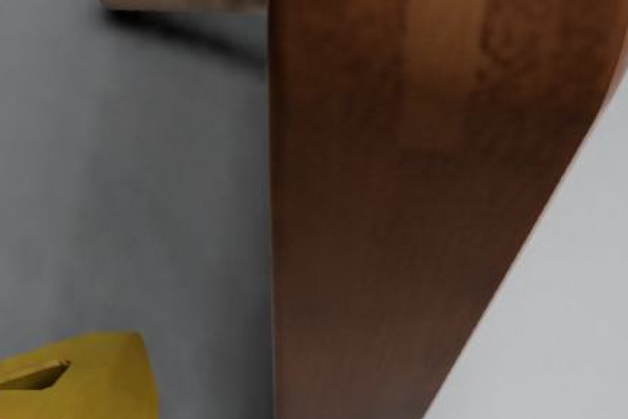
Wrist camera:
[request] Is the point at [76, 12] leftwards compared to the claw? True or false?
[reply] true
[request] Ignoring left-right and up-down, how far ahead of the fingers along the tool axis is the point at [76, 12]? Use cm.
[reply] 9.3
